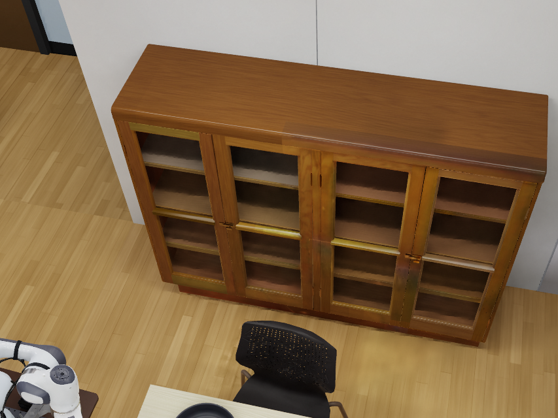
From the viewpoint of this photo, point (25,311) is 4.15 meters away.
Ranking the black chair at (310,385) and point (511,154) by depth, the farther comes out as the black chair at (310,385).
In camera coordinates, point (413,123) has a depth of 2.92 meters.
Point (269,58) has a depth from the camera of 3.24 meters.
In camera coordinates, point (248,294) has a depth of 3.93 meters.
